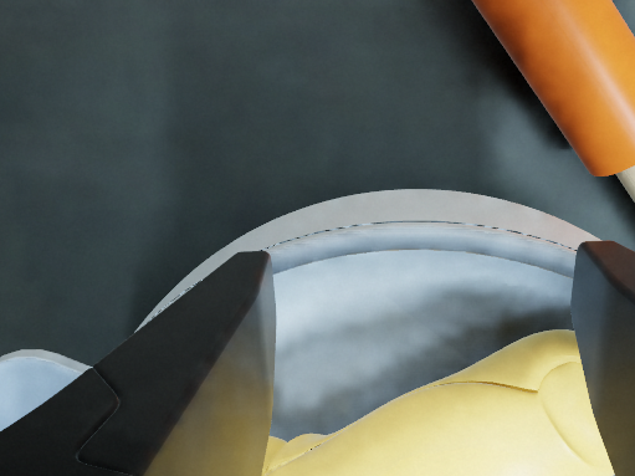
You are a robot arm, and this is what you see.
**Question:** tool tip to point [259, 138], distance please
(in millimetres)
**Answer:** 77

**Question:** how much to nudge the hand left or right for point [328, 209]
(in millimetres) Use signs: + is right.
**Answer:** -12

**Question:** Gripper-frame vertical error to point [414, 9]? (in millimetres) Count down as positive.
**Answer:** -17

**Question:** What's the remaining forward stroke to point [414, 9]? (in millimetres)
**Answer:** 72

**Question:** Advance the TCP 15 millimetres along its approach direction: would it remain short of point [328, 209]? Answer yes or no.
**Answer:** yes

